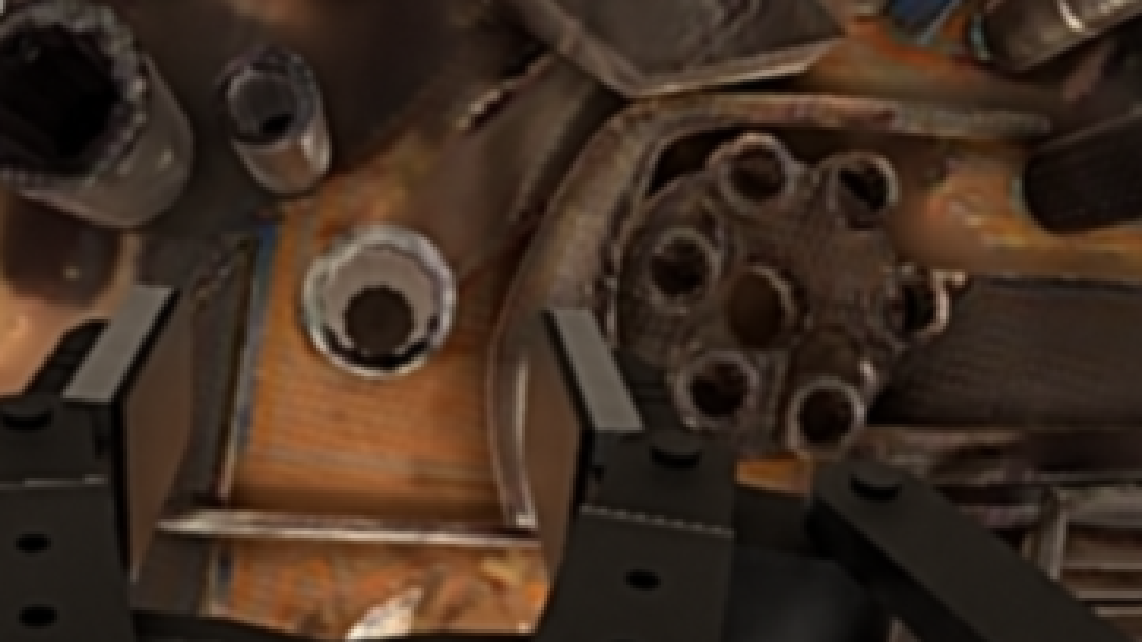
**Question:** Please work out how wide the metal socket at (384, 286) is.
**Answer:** ~18 millimeters.

